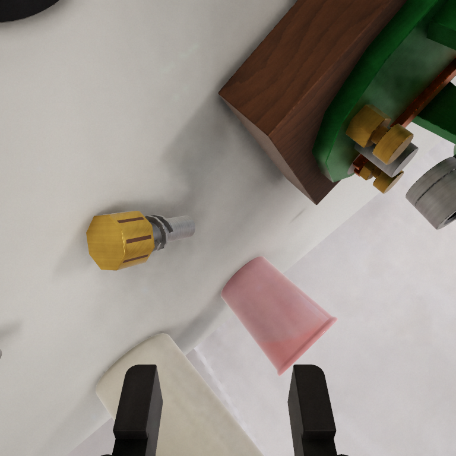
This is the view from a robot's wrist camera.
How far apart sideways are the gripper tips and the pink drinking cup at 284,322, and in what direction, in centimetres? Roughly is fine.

4 cm right

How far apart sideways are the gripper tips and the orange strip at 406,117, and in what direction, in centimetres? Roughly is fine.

9 cm right

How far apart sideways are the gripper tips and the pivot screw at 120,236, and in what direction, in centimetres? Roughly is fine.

4 cm left

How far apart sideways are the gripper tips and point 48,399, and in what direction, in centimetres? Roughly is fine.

11 cm left

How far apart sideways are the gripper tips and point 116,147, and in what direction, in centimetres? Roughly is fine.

4 cm left

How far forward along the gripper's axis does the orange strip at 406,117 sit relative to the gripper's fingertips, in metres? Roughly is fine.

around 0.12 m

